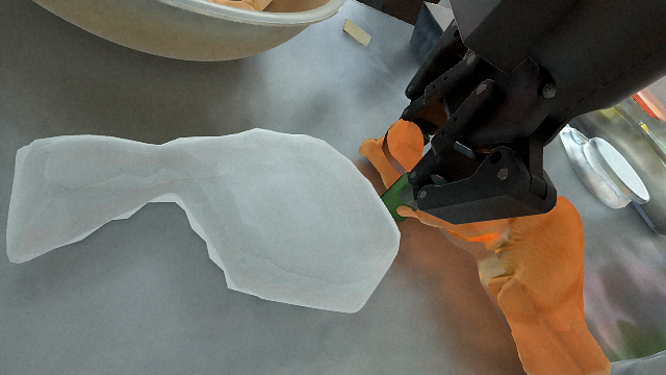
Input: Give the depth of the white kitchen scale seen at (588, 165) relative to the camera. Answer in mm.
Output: 471
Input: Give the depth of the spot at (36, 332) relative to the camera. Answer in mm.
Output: 112
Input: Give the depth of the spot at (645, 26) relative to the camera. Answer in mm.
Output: 107
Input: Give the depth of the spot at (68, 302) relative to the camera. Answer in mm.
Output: 120
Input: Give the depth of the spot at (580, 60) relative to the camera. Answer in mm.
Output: 119
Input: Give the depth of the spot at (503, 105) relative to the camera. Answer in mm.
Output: 149
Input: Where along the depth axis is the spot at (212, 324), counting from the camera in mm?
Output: 140
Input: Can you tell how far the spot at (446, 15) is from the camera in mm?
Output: 409
